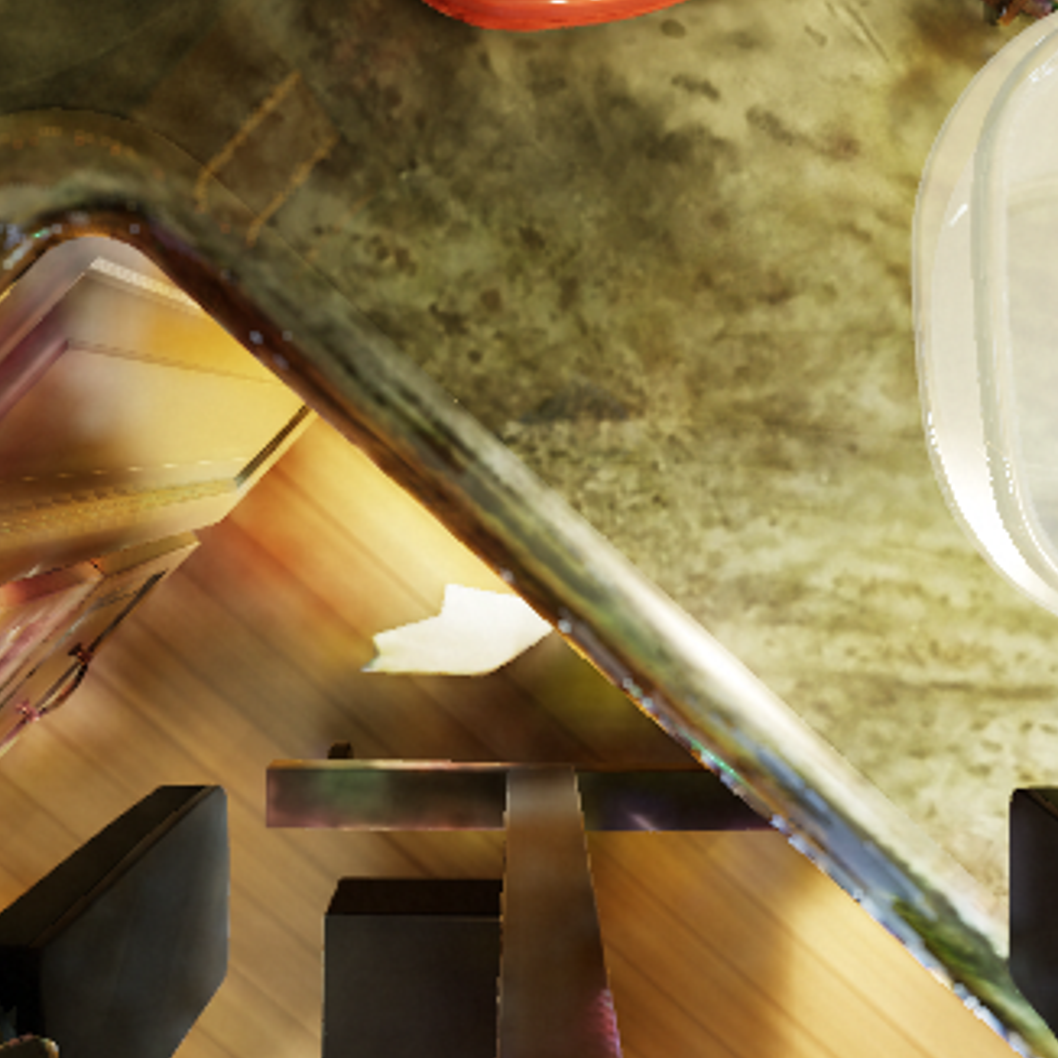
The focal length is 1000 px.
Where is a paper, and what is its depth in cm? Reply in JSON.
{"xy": [478, 640], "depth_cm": 123.3}
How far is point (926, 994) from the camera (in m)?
1.297
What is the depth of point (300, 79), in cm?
30.2
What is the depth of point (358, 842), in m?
1.241
